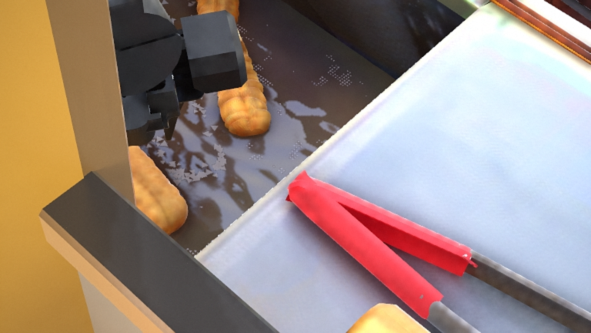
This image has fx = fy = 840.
Prompt: Tell me the distance from the viewpoint to the spot at pixel (499, 109). Give it in inches. Number only.
Response: 24.4

Prompt: Looking at this photo, what's the depth of the spot at pixel (188, 183) (inches)? Number only.
Response: 28.7

Prompt: From the camera, how far is the spot at pixel (358, 75) (inches)? Number only.
Response: 32.2

Prompt: Work out how much farther the spot at pixel (439, 18) lies from the camera than the spot at pixel (76, 75) does. Give it in inches. Number only.
Response: 19.0

